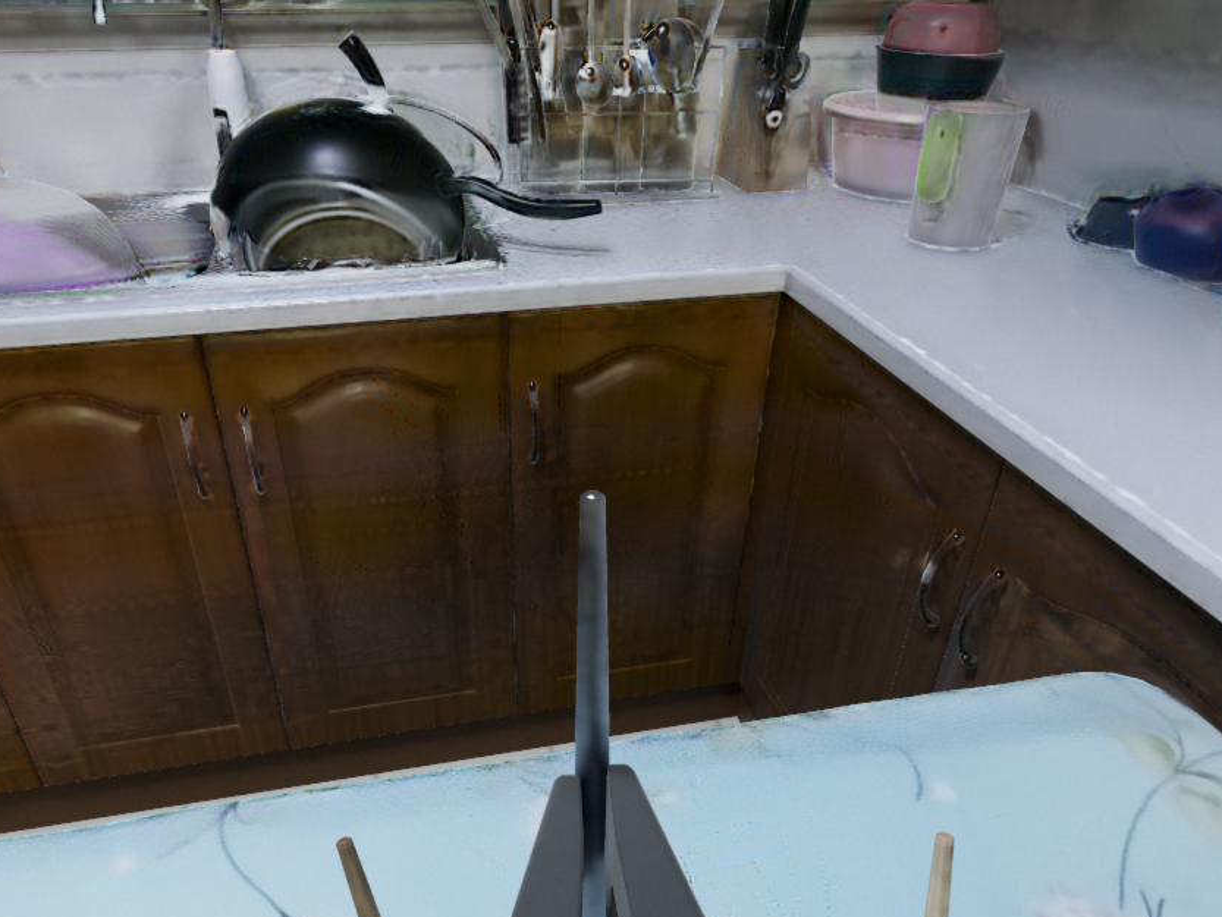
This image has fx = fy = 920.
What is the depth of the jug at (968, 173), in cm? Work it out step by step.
Actual span ≈ 19.9 cm
Opposite edges: (956, 247), (980, 101)
Apparent span = √((980 - 956)² + (247 - 101)²) = 148 px
Depth = focal length · actual span / apparent span = 920 · 19.9 / 148 = 123.7 cm
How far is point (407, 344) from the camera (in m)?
1.124
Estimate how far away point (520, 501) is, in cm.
128.2
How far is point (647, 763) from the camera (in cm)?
54.2
